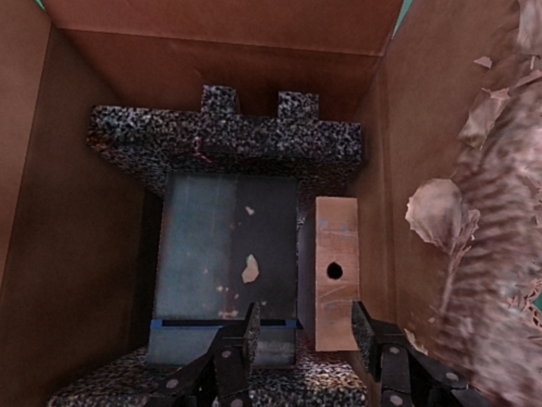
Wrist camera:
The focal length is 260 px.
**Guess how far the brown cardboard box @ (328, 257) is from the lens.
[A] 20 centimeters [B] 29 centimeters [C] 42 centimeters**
B

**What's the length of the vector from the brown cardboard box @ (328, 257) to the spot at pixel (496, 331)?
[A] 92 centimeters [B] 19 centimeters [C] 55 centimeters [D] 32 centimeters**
B

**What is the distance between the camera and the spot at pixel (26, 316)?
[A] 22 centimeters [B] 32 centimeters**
A

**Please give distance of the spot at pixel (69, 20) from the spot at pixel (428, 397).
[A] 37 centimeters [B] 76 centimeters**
A

